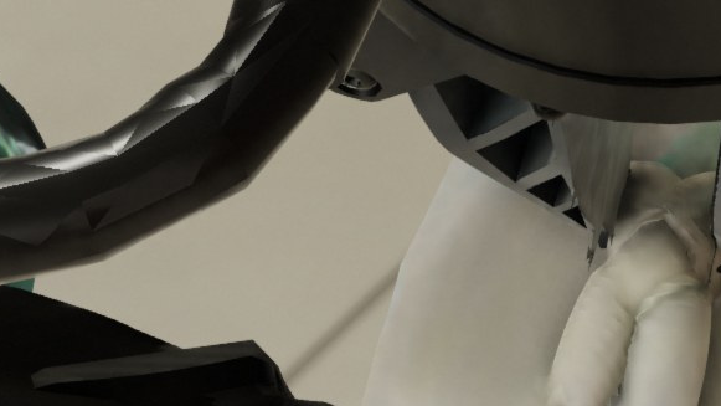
Judging by eye, the black cloth at [60, 402] is 48.1 cm from the camera.
From where the picture was taken, pixel [719, 402] is about 37.1 cm away.
In the real scene, the black cloth at [60, 402] and pixel [644, 190] are separated by 14.2 cm, point to point.
The estimated distance from pixel [701, 246] to pixel [326, 37] is 18.5 cm.
